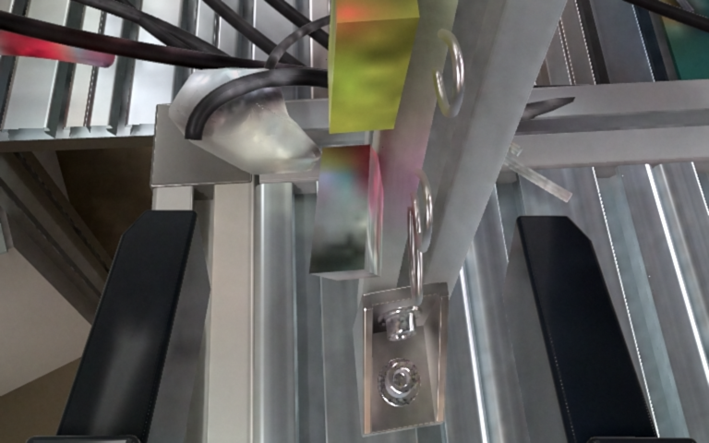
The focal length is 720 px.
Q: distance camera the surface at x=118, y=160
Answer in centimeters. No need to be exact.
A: 115cm
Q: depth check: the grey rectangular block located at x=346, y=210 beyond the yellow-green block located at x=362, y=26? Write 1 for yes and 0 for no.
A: 1
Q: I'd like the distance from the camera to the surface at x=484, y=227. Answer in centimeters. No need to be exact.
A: 27cm
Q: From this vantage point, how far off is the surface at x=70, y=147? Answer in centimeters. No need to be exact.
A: 36cm
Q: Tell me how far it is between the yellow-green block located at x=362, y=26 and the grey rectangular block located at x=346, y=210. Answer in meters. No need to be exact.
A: 0.04m
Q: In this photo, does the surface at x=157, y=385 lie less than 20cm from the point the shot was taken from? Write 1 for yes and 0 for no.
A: 1
